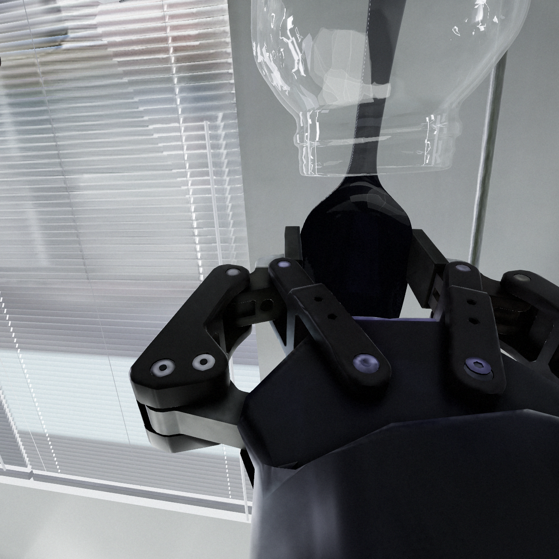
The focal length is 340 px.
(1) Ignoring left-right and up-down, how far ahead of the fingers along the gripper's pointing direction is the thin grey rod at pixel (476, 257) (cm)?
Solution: 28.6 centimeters
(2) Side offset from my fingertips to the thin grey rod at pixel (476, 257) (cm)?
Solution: 24.2 centimeters right
